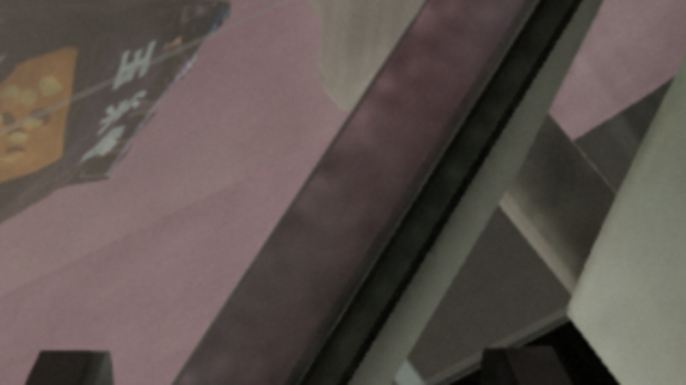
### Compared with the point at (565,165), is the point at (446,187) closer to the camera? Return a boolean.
true

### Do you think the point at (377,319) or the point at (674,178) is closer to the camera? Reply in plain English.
The point at (377,319), it seems.

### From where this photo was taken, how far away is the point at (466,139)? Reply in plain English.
Its depth is about 6.3 inches.

